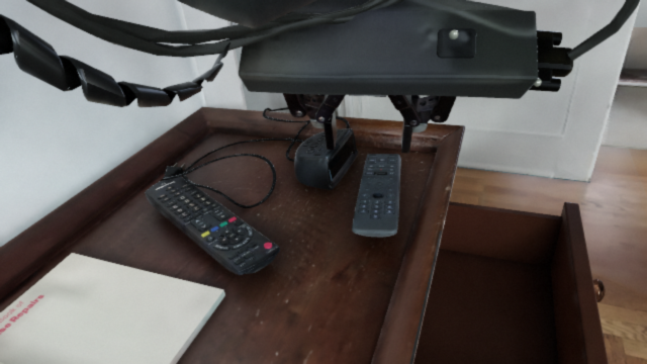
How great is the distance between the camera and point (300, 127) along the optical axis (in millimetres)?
657

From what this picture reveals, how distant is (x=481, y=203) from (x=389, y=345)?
4.438ft

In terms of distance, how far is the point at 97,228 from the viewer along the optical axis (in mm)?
512

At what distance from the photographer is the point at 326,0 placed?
228 millimetres

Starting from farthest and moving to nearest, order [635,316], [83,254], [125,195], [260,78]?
[635,316] → [125,195] → [83,254] → [260,78]

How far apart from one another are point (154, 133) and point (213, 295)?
15.15 inches

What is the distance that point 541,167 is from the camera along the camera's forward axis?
1.650 meters

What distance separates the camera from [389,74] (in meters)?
0.204

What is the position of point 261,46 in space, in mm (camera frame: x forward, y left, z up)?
(215, 31, 67)

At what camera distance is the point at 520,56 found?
0.197 metres

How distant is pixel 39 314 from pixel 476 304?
1.502ft

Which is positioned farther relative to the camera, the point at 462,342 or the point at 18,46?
the point at 462,342

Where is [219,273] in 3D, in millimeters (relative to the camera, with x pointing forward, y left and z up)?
(429, 102, -90)

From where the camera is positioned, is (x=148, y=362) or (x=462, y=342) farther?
(x=462, y=342)

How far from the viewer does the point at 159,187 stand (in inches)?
20.73

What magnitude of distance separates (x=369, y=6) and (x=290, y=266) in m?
0.280

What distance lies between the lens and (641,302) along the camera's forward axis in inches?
45.12
